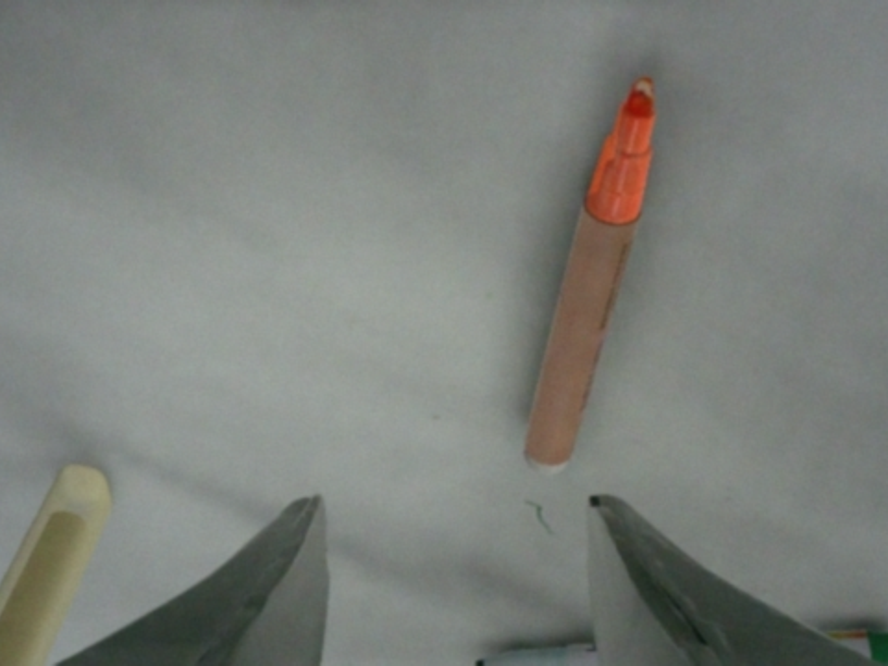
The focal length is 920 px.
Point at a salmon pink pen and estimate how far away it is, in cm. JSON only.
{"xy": [592, 302], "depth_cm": 18.1}
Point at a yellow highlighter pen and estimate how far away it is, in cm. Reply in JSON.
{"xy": [47, 585], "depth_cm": 23.6}
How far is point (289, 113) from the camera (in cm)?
17.1
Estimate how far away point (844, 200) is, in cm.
17.1
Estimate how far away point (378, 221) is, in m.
0.188
